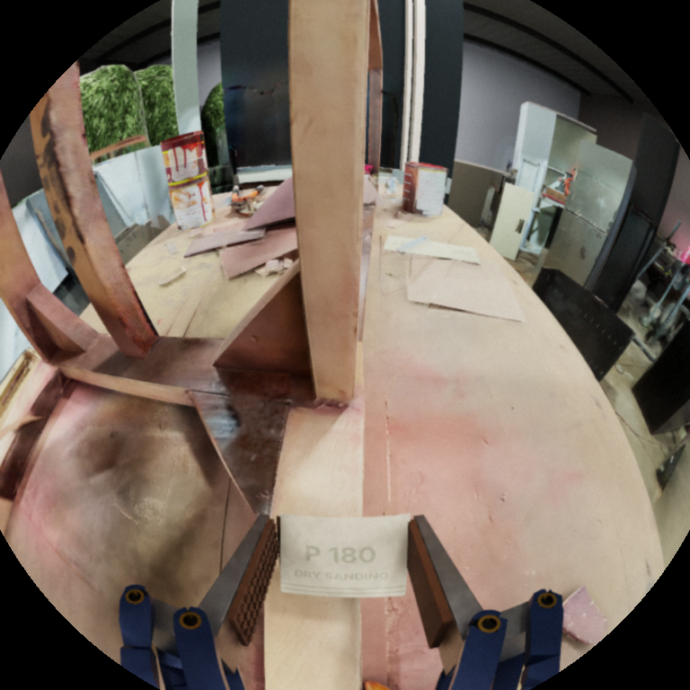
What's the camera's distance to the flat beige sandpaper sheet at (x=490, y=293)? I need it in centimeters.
About 35.9 centimetres.

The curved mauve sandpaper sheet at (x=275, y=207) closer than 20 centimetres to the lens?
no

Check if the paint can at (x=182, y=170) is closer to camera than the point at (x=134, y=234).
yes

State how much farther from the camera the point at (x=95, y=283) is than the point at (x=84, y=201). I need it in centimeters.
Approximately 3.5 centimetres.

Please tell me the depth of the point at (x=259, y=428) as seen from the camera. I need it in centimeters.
Estimated at 17.3 centimetres.

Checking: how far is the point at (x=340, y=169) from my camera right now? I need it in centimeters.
Roughly 8.5 centimetres from the viewpoint.

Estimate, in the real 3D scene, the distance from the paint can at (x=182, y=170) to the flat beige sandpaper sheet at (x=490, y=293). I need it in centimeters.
Around 71.8 centimetres, point to point.

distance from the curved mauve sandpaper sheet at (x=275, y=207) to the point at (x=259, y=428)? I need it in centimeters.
My estimate is 47.3 centimetres.

